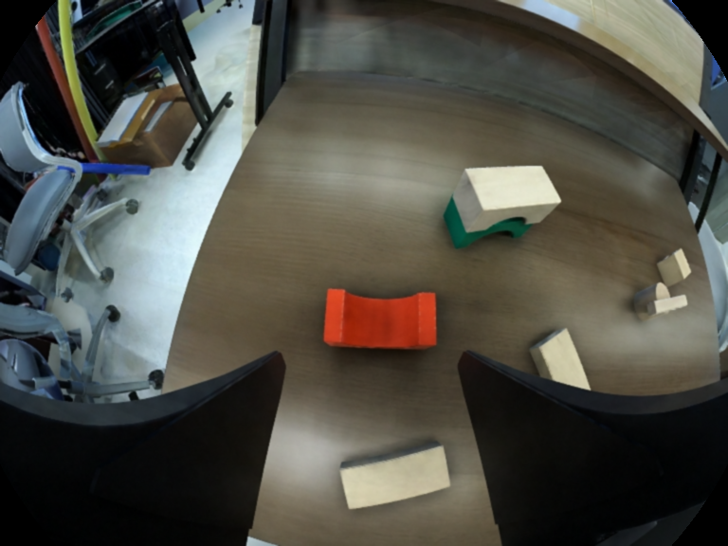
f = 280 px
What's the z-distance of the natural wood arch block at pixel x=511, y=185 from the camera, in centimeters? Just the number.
14.5
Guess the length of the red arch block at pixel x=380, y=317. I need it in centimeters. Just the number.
5.9
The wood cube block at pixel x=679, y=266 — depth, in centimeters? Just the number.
16.0
